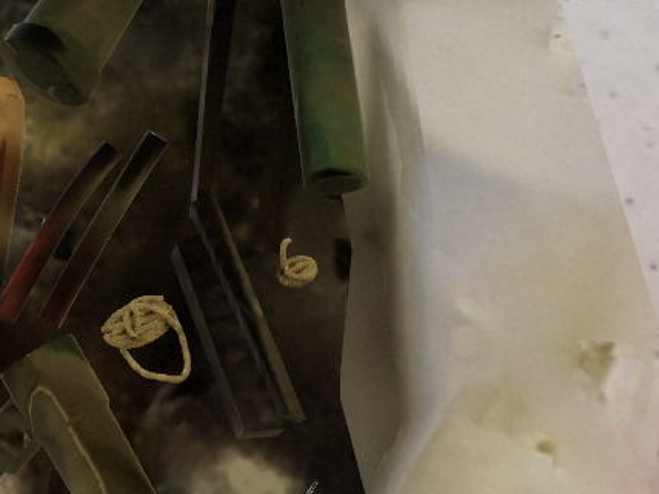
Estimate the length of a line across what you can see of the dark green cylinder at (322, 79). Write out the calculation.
Actual size ≈ 3.6 cm
Edges: (291, 83), (355, 75)
Apparent size = sqrt((355 - 291)^2 + (83 - 75)^2) = 64 px
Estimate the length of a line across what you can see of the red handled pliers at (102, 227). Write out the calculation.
Actual size ≈ 11.7 cm
Edges: (44, 326), (157, 135)
Apparent size = sqrt((157 - 44)^2 + (326 - 135)^2) = 222 px
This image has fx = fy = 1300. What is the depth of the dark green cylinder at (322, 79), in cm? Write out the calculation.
Distance from the camera = focal length * actual size / apparent size = 1300 * 3.6 / 64 = 73.1 cm
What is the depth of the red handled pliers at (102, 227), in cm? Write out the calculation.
Distance from the camera = focal length * actual size / apparent size = 1300 * 11.7 / 222 = 68.5 cm
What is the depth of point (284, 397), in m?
0.646
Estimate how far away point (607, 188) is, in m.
0.665
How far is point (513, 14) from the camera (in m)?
0.690
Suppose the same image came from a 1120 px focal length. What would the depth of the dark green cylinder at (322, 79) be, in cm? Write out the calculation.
Distance from the camera = focal length * actual size / apparent size = 1120 * 3.6 / 64 = 63.0 cm
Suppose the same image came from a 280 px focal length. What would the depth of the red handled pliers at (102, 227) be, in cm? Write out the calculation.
Distance from the camera = focal length * actual size / apparent size = 280 * 11.7 / 222 = 14.8 cm
